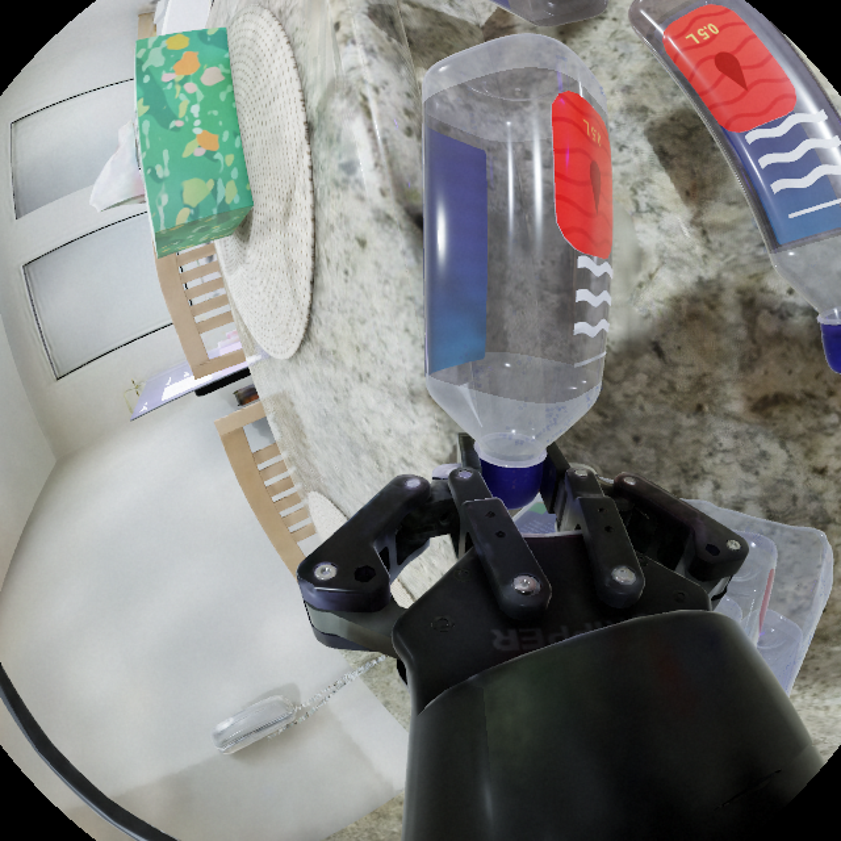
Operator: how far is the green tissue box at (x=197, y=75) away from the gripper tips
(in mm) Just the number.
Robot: 414
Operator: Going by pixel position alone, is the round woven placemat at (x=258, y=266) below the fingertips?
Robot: no
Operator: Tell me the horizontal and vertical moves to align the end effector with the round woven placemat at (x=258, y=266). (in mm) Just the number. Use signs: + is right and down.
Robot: -207, -108
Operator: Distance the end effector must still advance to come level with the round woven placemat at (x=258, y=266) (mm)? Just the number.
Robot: 185
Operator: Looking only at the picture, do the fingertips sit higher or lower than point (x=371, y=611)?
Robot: higher
